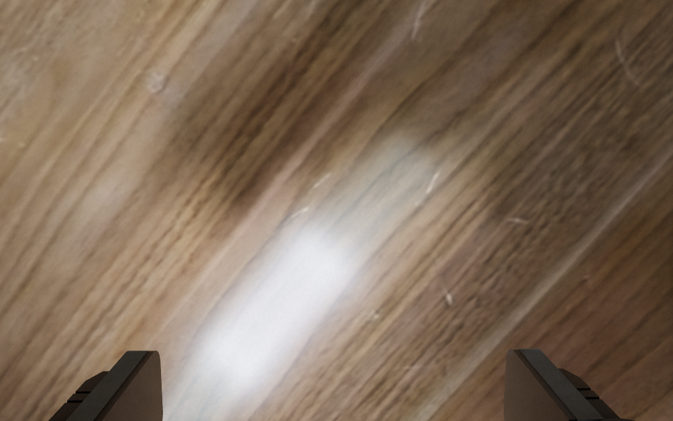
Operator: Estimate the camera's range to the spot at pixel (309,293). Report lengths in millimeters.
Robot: 228 millimeters
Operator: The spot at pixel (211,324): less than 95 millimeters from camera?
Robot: no
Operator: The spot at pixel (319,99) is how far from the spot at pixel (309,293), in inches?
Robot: 2.9 inches
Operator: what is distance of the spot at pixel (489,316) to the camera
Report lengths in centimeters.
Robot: 23.1 centimeters
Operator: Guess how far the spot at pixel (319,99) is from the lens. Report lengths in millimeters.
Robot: 217 millimeters
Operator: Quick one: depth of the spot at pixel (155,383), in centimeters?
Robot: 13.9 centimeters
